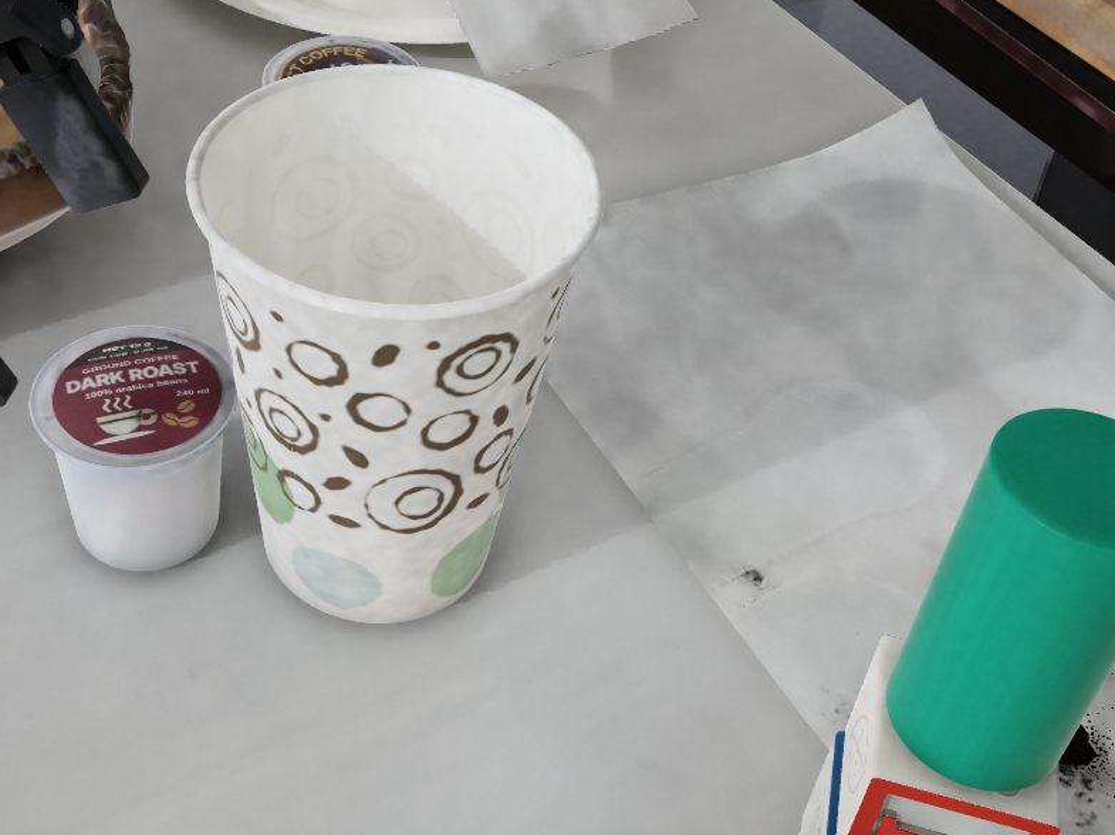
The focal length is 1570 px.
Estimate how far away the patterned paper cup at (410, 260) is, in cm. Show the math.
Actual size: about 12.6 cm
Opposite edges: (367, 65), (480, 573)
Size in pixels = sqrt((480 - 367)^2 + (573 - 65)^2) = 520 px
Depth = focal length * actual size / size in pixels = 1570 * 12.6 / 520 = 38.0 cm
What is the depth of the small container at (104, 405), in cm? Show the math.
Actual size: about 6.1 cm
Opposite edges: (105, 329), (195, 553)
Size in pixels = sqrt((195 - 105)^2 + (553 - 329)^2) = 241 px
Depth = focal length * actual size / size in pixels = 1570 * 6.1 / 241 = 39.7 cm
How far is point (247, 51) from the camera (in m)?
0.582
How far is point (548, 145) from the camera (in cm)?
35.3
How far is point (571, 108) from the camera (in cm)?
56.1
